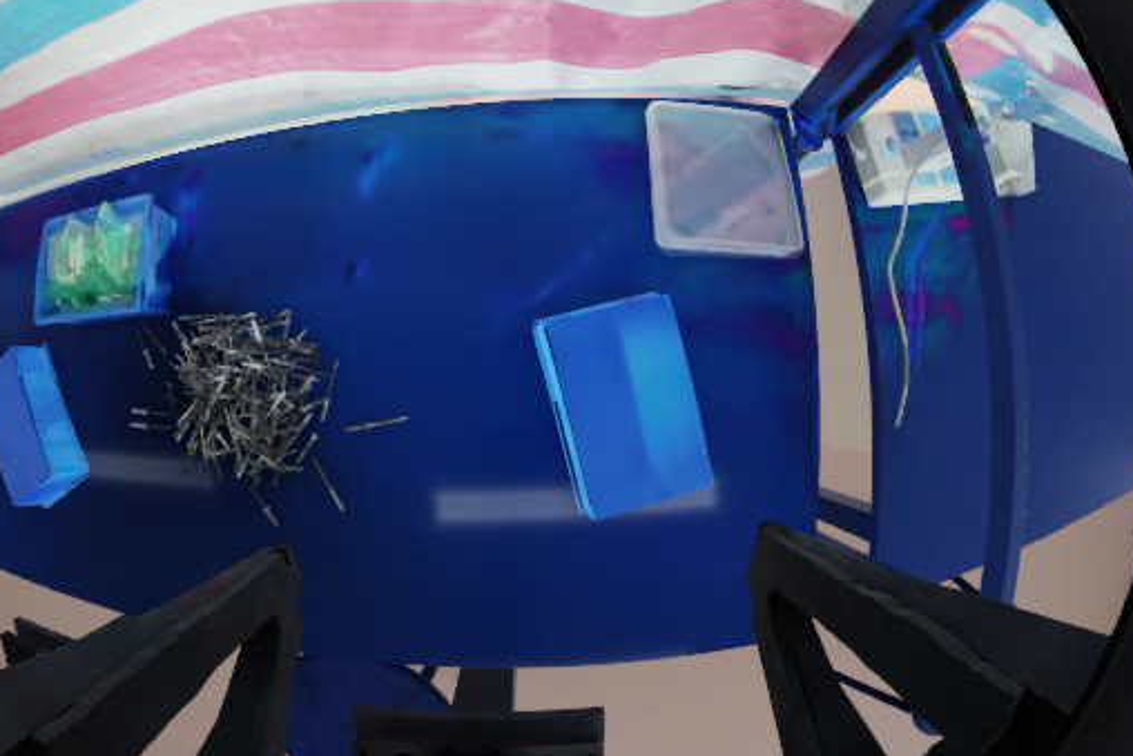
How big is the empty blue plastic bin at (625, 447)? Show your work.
Real size ≈ 13.3 cm
Edges: (599, 305), (649, 503)
Size in pixels = √((649 − 599)² + (503 − 305)²) = 204 px
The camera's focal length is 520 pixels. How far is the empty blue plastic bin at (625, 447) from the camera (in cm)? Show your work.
Distance = focal length × real size ÷ size in pixels = 520 × 13.3 ÷ 204 = 33.9 cm
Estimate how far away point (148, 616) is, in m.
0.055
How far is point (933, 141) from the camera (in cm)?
33.7
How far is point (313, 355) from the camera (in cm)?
37.6
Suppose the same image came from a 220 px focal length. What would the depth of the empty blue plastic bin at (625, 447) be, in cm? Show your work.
Distance = focal length × real size ÷ size in pixels = 220 × 13.3 ÷ 204 = 14.3 cm
